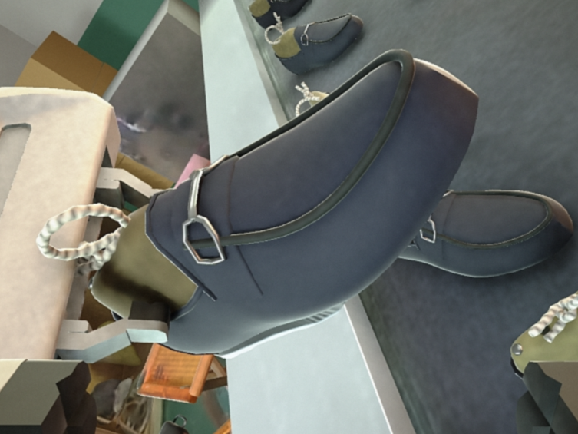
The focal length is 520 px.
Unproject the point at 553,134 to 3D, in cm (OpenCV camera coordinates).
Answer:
(25.8, -8.1, 50.4)

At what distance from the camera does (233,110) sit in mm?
1261

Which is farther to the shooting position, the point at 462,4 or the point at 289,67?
the point at 289,67

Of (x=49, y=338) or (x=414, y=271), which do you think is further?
(x=414, y=271)

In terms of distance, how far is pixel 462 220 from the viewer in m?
0.469

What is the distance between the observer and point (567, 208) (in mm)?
453

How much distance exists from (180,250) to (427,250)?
0.328 meters

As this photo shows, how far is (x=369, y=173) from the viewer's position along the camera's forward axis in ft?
0.587

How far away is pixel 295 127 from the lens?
8.77 inches

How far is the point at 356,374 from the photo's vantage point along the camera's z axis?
50.8cm

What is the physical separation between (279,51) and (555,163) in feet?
2.390

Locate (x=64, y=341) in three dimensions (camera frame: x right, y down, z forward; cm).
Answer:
(-10.1, 5.6, 23.4)

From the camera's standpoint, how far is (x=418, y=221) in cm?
18.5

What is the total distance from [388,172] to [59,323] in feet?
0.530

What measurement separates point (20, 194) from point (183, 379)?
1.191m

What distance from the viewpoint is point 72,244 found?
0.252m

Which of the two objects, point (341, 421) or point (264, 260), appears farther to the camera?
point (341, 421)
